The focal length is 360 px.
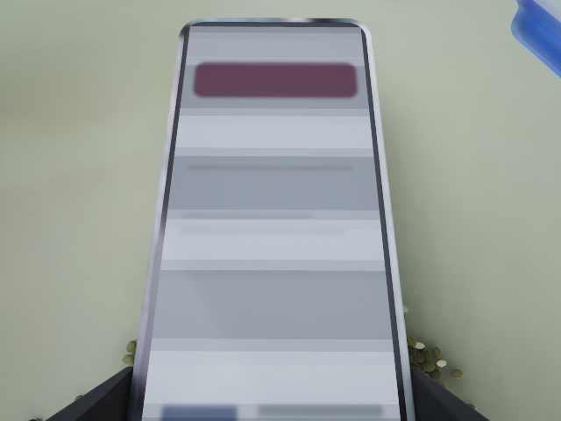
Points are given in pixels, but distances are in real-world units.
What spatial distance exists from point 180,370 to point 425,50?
0.225m

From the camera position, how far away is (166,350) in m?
0.098

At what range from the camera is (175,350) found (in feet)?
0.323

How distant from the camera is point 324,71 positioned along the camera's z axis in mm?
133

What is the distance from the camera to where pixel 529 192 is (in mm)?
190

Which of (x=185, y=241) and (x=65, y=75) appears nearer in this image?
(x=185, y=241)

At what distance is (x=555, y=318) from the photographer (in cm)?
16.8

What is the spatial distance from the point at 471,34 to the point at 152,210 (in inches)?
8.79

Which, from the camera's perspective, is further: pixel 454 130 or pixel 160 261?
pixel 454 130

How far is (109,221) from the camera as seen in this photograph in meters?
0.187

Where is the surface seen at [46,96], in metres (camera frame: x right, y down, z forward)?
(-0.141, -0.068, 0.215)

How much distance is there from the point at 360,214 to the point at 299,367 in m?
0.049

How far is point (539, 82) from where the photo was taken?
0.214 metres

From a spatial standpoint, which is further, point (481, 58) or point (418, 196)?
point (481, 58)

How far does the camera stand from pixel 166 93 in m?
0.215

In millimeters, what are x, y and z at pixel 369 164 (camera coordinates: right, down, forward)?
(30, -15, 119)

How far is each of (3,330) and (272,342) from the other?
0.148 metres
